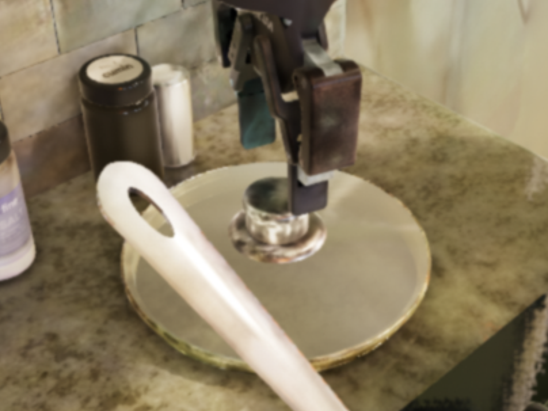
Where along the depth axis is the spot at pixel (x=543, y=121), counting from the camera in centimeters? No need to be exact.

118

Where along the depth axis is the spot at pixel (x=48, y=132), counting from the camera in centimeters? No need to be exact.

63

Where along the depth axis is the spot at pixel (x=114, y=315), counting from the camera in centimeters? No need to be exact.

56

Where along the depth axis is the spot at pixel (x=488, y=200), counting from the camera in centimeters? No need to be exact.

65

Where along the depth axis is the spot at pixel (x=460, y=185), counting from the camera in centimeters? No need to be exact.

66

